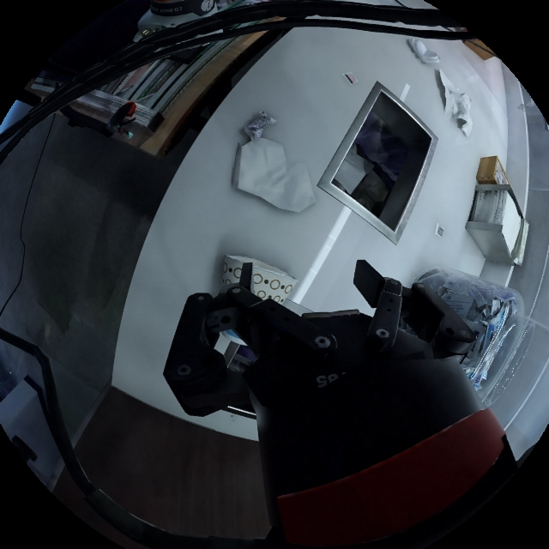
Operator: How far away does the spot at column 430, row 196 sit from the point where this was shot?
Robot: around 0.343 meters
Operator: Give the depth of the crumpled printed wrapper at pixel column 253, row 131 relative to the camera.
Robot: around 0.268 meters
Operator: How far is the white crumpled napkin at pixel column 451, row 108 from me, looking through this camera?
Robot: around 0.287 meters
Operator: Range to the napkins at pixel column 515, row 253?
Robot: around 0.293 meters
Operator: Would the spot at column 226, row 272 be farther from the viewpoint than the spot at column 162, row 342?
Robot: no
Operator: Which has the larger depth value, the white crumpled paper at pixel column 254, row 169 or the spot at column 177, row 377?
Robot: the white crumpled paper at pixel column 254, row 169
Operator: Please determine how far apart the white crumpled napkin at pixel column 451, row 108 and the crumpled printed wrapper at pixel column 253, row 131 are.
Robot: around 0.515 meters
